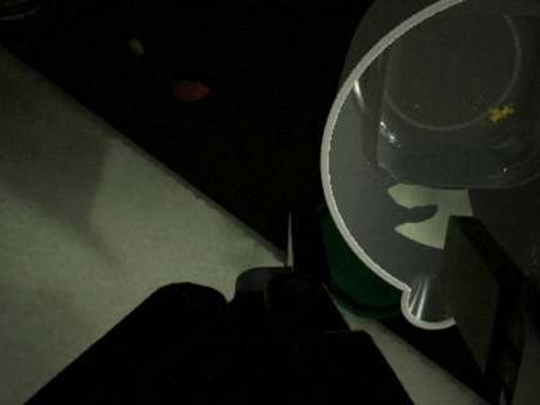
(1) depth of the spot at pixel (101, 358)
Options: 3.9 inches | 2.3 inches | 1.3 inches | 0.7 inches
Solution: 3.9 inches
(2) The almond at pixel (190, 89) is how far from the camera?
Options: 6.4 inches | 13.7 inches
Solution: 13.7 inches
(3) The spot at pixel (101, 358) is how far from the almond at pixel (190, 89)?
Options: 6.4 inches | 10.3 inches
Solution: 10.3 inches
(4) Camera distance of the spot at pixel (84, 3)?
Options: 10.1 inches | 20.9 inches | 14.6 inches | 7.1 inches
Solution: 10.1 inches
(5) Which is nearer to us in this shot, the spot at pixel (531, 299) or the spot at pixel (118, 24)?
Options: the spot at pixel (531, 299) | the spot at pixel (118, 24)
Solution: the spot at pixel (531, 299)
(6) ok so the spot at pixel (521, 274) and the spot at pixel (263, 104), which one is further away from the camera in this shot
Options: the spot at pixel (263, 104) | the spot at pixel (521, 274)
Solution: the spot at pixel (263, 104)
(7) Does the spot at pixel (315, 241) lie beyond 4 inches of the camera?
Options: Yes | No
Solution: Yes
